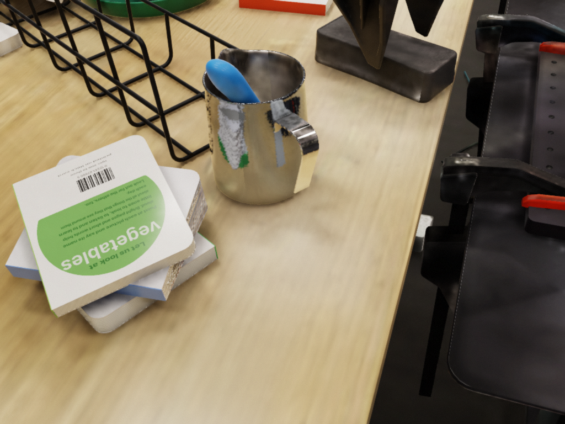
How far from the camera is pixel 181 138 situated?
501 mm

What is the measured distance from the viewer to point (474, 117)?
72.5 centimetres

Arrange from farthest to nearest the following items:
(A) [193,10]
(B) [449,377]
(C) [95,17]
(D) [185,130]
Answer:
(B) [449,377], (A) [193,10], (D) [185,130], (C) [95,17]

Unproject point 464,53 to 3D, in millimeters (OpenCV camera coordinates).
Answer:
(621, -542, 2062)

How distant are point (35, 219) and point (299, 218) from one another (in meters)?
0.17

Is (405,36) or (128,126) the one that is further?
(405,36)

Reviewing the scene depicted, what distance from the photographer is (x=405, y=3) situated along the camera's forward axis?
2.189 ft

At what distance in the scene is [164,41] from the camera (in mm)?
625

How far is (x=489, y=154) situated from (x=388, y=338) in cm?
26.0

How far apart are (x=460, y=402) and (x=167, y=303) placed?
2.977 feet

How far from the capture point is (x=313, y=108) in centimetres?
52.5

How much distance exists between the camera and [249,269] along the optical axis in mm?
393

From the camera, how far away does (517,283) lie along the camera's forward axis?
436 millimetres

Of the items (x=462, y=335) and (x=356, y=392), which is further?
(x=462, y=335)

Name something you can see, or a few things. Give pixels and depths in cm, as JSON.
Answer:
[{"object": "silver metal pitcher", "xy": [273, 150], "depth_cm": 40.4}, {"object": "black wire rack", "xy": [190, 154], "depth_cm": 47.5}, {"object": "blue fork", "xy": [232, 85], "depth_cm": 36.4}]

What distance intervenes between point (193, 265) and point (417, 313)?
97.6 centimetres

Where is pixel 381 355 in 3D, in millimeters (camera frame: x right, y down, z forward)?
(56, 82, 342)

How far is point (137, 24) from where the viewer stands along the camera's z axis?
0.66 metres
